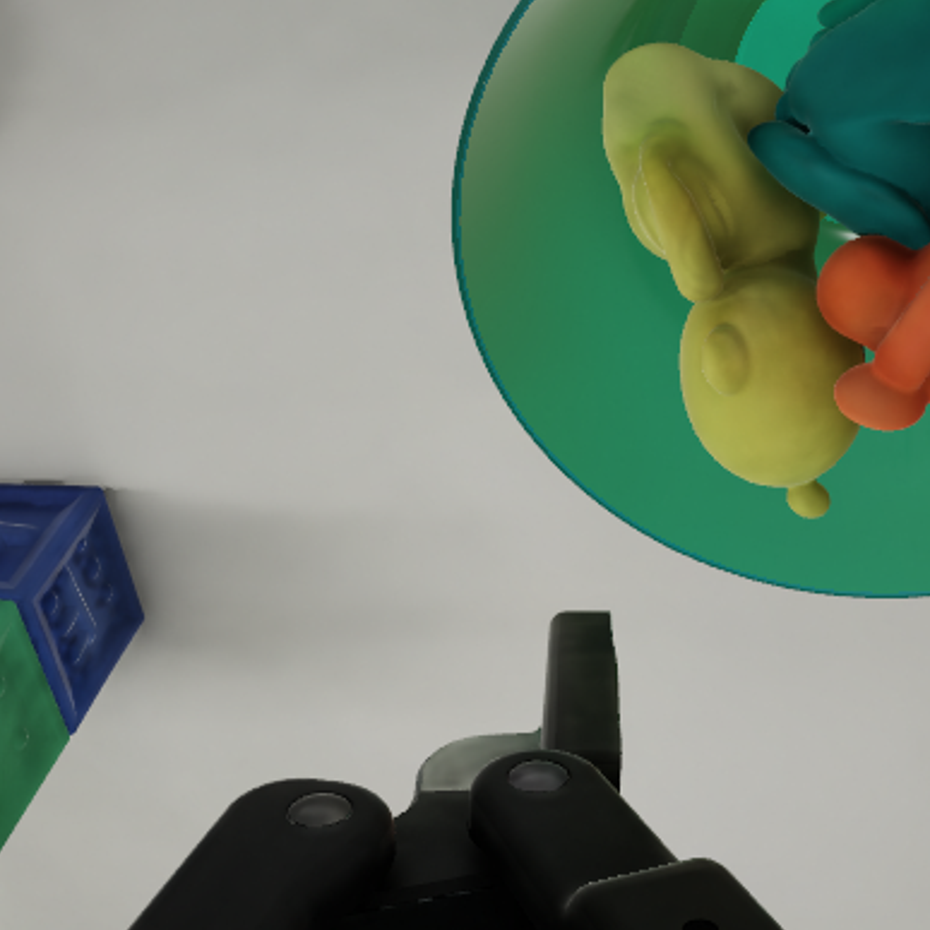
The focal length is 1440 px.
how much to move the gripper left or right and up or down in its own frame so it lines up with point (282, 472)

It's 4.5 inches left and 2.0 inches down.

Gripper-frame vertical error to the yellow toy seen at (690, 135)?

It's 2.0 inches up.

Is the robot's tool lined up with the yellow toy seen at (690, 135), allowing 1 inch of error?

nope

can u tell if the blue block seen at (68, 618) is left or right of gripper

Left, that's it.

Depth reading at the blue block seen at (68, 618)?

Close to 16.4 inches.

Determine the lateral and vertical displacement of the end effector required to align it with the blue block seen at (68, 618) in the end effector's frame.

Go 6.9 inches left and 3.6 inches down.

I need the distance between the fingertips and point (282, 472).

10.5 inches away.

